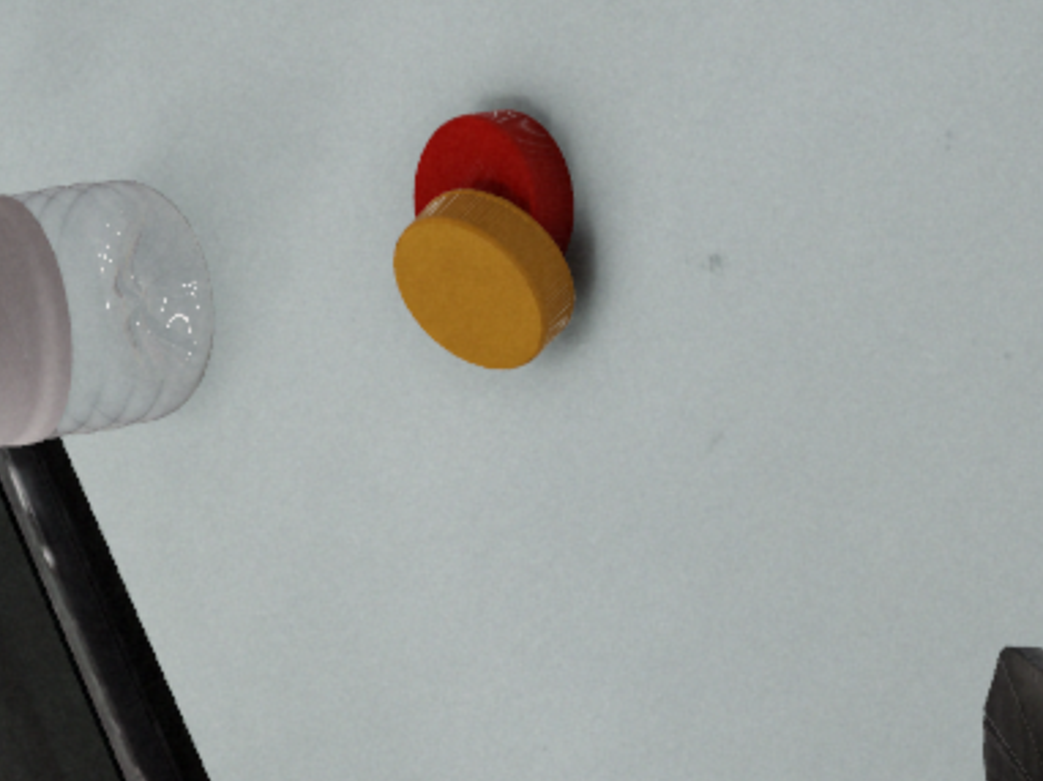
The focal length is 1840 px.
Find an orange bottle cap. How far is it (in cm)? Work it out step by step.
Location: (495, 279)
Edges: (420, 215), (548, 343)
Size in pixels = √((548 - 420)² + (343 - 215)²) = 181 px
True size ≈ 3.8 cm
Depth = focal length · true size / size in pixels = 1840 · 3.8 / 181 = 38.6 cm
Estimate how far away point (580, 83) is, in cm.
38.6
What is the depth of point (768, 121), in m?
0.35
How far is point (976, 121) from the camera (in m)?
0.32
